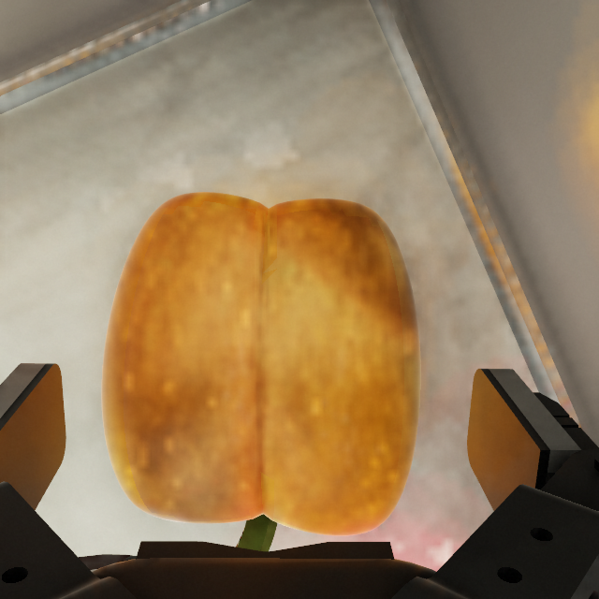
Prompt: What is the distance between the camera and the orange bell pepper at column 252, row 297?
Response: ~14.3 centimetres.

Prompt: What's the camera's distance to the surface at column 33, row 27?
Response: ~17.6 centimetres.

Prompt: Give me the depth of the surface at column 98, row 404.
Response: ~20.9 centimetres.

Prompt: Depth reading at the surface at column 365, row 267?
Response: ~14.6 centimetres.

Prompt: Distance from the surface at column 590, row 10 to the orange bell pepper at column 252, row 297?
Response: ~7.9 centimetres.

